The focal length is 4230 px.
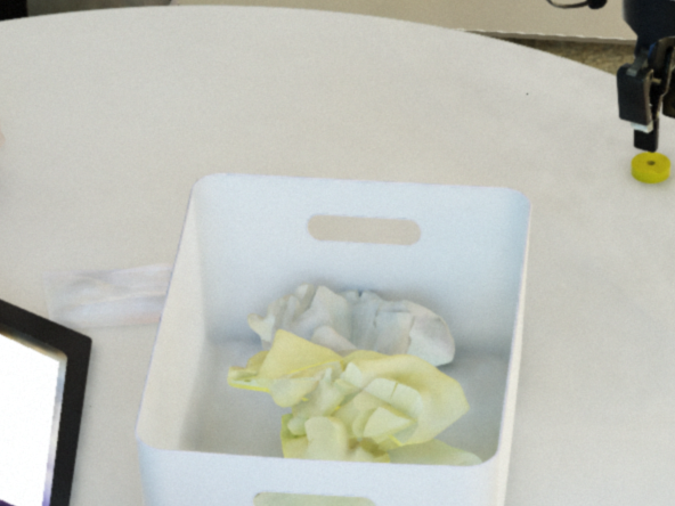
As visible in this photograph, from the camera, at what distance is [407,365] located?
136.30 inches

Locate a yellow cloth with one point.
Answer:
(383, 382)

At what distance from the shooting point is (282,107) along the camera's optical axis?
156.64 inches

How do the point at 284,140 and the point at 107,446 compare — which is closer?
the point at 107,446

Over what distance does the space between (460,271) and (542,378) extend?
116 mm

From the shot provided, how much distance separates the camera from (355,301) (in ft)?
11.940

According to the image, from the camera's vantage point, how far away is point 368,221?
3825 millimetres

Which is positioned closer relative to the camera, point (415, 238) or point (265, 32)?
point (415, 238)

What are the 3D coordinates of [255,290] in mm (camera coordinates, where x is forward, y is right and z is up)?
(3667, -71, -32)

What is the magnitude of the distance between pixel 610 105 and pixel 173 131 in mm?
410

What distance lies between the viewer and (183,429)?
3.568 meters

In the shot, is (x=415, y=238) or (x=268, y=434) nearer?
(x=268, y=434)

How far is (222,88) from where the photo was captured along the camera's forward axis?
4.007 m

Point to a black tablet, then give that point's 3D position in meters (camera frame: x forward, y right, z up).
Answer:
[10, 370], at (3.585, -0.277, -0.100)

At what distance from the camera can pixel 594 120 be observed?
155.59 inches

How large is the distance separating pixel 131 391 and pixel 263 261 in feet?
0.527

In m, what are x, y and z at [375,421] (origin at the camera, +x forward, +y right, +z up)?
(3.412, 0.031, -0.136)

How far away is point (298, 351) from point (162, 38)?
651mm

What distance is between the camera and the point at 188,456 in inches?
130.01
